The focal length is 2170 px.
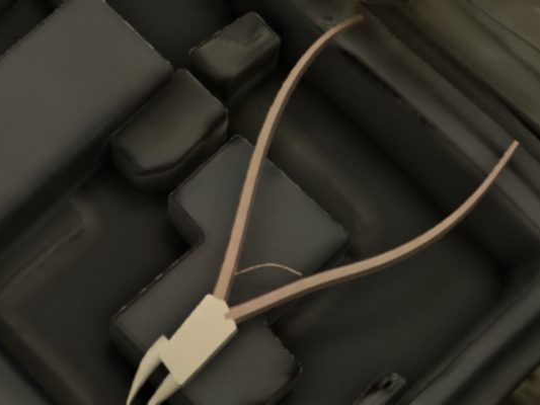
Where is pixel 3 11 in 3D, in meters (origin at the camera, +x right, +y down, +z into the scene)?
(-0.067, -0.048, 0.543)

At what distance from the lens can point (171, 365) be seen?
1.611ft

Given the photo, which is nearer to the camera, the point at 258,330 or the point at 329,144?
the point at 258,330

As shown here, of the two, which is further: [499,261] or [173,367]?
[499,261]

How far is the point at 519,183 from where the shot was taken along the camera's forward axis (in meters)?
0.499

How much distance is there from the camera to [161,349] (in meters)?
0.492

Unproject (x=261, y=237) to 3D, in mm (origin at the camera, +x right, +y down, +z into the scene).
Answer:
(-2, 8, 507)

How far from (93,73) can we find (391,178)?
0.078m

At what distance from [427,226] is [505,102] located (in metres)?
0.039

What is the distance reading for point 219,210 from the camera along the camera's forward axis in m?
0.509

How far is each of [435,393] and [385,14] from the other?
0.308 feet

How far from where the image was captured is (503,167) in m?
0.497

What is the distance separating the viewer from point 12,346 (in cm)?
51.5

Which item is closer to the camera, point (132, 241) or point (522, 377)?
point (522, 377)

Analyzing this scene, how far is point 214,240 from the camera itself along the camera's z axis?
1.661 feet

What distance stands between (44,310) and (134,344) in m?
0.031

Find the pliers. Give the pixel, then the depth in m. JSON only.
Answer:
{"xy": [180, 348], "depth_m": 0.492}

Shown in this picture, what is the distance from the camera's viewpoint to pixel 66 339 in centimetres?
51.6
